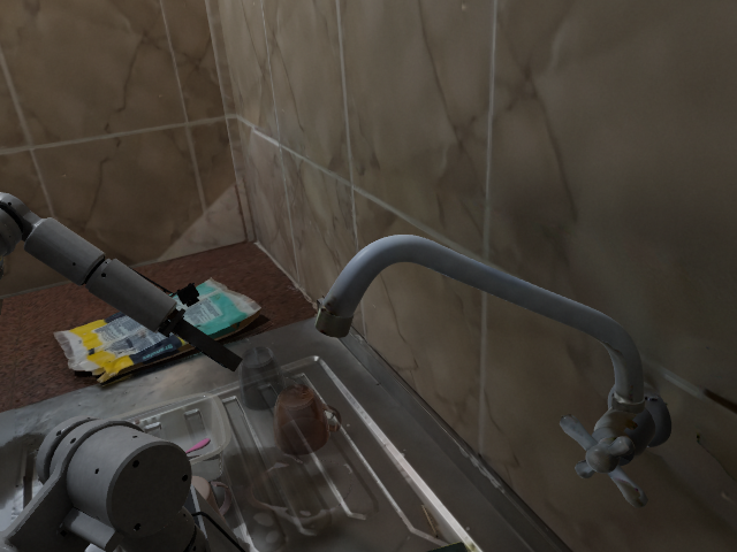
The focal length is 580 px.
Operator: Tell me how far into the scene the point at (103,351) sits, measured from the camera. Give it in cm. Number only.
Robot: 112
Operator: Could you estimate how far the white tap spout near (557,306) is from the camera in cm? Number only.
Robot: 42
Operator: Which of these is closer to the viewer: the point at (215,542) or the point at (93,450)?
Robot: point at (93,450)
